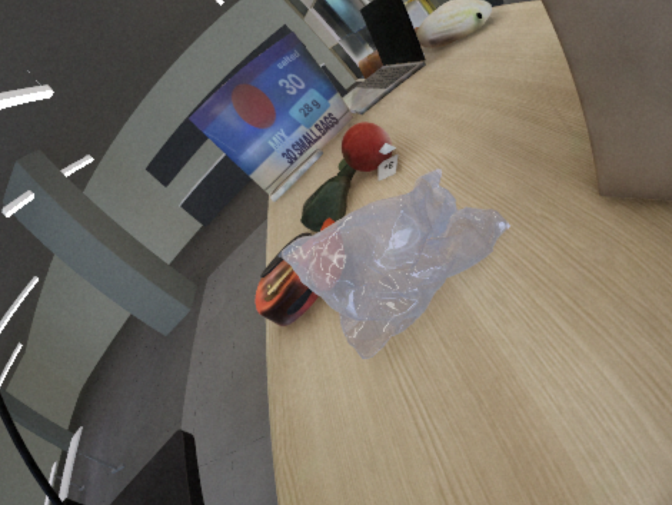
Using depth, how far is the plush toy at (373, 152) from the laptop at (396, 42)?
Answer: 51.3 centimetres
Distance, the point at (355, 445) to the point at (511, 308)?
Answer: 14.8 centimetres
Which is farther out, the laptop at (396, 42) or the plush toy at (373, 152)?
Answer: the laptop
